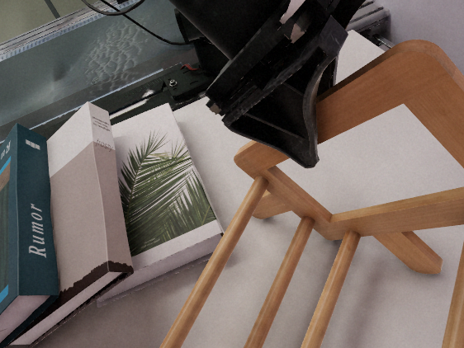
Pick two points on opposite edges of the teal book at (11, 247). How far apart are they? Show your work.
Real span ≈ 28.0 cm
Endpoints: (9, 342), (15, 124)
Span in the image = √((15 - 9)² + (342 - 124)²) = 218 px
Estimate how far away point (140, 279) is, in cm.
39.9
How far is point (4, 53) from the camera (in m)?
0.885
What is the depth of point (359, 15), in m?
0.622
